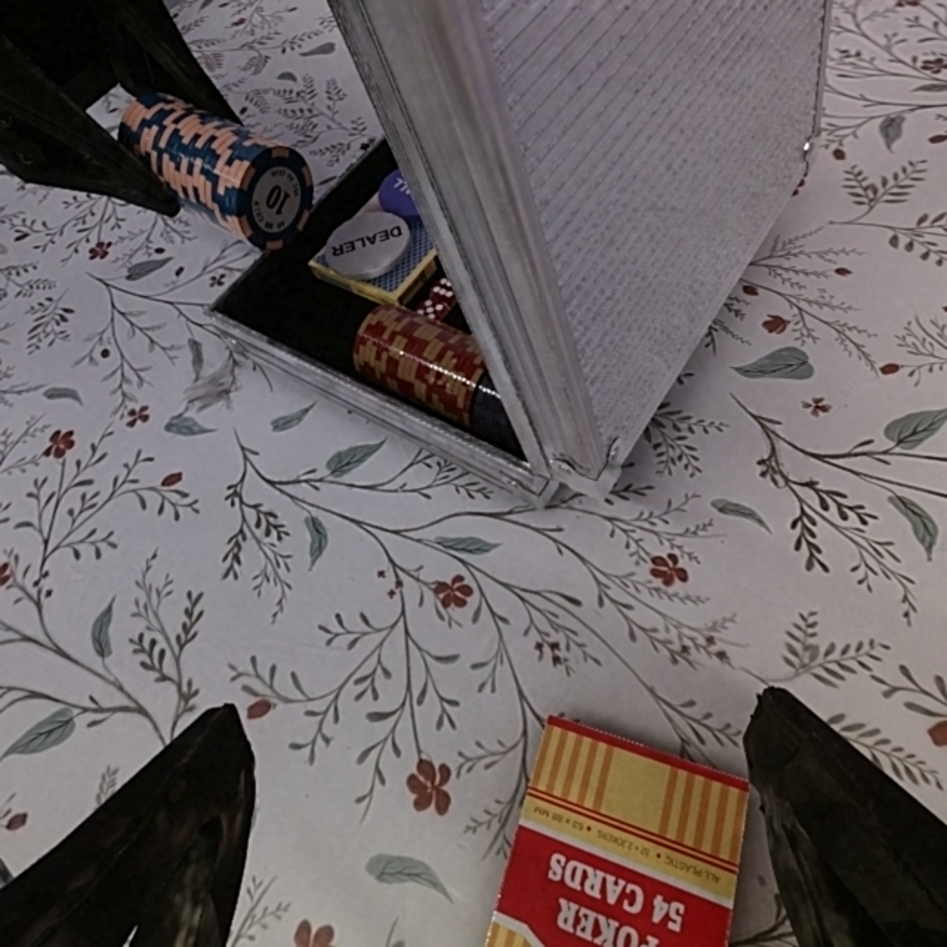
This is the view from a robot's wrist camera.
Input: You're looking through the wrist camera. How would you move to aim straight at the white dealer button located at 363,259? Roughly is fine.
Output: Approximately 0.07 m to the left and 0.01 m up.
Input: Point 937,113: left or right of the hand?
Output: Right, I think.
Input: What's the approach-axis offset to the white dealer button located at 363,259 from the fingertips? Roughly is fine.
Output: The white dealer button located at 363,259: 0.28 m.
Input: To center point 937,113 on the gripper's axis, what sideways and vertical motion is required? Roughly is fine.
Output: The in-plane displacement from the gripper axis to point 937,113 amounts to 0.25 m to the right and 0.07 m up.
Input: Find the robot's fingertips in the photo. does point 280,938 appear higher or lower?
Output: Point 280,938 is lower in the photo.
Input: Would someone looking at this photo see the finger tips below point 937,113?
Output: Yes.
